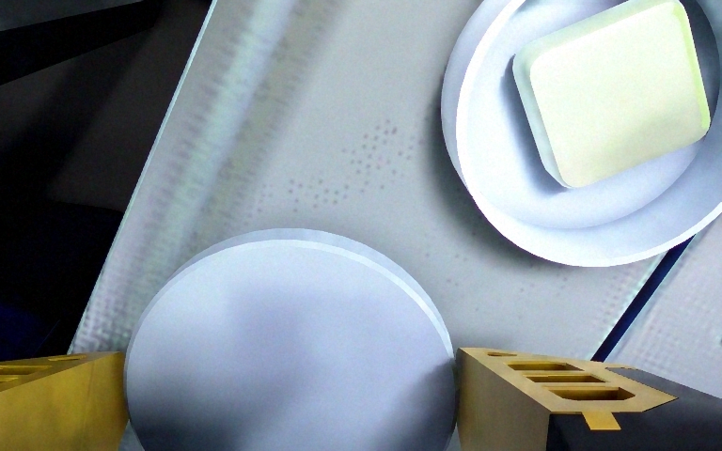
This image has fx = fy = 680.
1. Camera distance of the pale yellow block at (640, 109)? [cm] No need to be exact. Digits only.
14
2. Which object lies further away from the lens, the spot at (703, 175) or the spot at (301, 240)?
spot at (703, 175)
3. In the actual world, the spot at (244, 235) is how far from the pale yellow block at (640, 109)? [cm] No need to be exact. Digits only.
8
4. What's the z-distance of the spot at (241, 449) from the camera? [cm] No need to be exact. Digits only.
14
